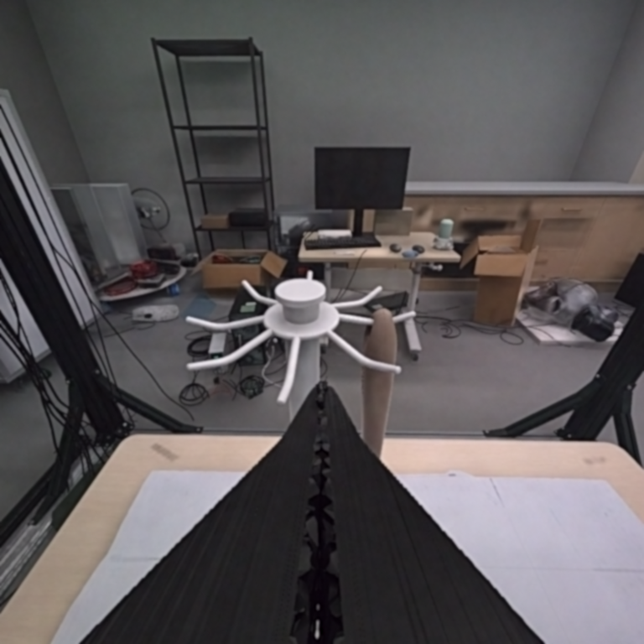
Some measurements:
**Estimate, in the real 3D scene, the distance from pixel <230, 341> to the white utensil stand at <306, 309>. I need it in cm. Answer in a sentence.**
The 3D distance between pixel <230, 341> and the white utensil stand at <306, 309> comes to 195.5 cm.

**Tell me the distance between the camera and pixel <589, 630>. I need it in cm. Tell me briefly.**
Pixel <589, 630> appears at a camera distance of 35.5 cm.

**For this image, determine the depth of the white utensil stand at <306, 309>. I need it in cm. Answer in a sentence.**
The estimated depth of the white utensil stand at <306, 309> from the camera is 14.4 cm.

**How far is pixel <589, 630> located from pixel <350, 405> in cm? Answer in a sentence.**
Measured point to point, pixel <589, 630> and pixel <350, 405> are 118.2 cm apart.

**What's the range from the camera to pixel <350, 405> in cm? Tell me briefly.**
The camera is separated from pixel <350, 405> by 152.3 cm.

**I'd like the distance from the camera to pixel <230, 341>. I need it in cm. Tell me briefly.**
Pixel <230, 341> sits 199.9 cm from the camera.

**Where along the depth axis is pixel <536, 537>, counting from the camera in cm? Tell me briefly.**
The range from the camera to pixel <536, 537> is 43.9 cm.

**So how far away from us is pixel <513, 547> in this picture in cm? Answer in a sentence.**
In this image, the depth of pixel <513, 547> is roughly 42.7 cm.

